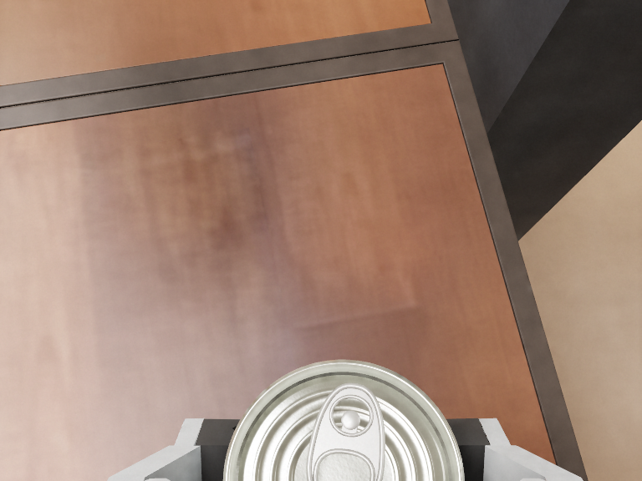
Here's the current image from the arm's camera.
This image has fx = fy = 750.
Now determine: the spot at <581, 149> or the spot at <519, 310>, which is farther from the camera? Reply in plain English. Of the spot at <581, 149> and the spot at <519, 310>, the camera is farther from the spot at <581, 149>.
Now determine: the spot at <569, 336> or the spot at <18, 311>, which is farther from the camera? Reply in plain English. Of the spot at <569, 336> and the spot at <18, 311>, the camera is farther from the spot at <569, 336>.
Now determine: the spot at <372, 416> or the spot at <206, 396>, which is farther from the camera? Reply in plain English. Of the spot at <372, 416> and the spot at <206, 396>, the camera is farther from the spot at <206, 396>.
So how far away from us is the spot at <16, 325> in this picture? Reply in plain English. The spot at <16, 325> appears at a camera distance of 30.4 centimeters.
How far from the spot at <16, 325> is the spot at <18, 311>? Reply in plain English. The Euclidean distance from the spot at <18, 311> to the spot at <16, 325> measures 0.6 centimeters.
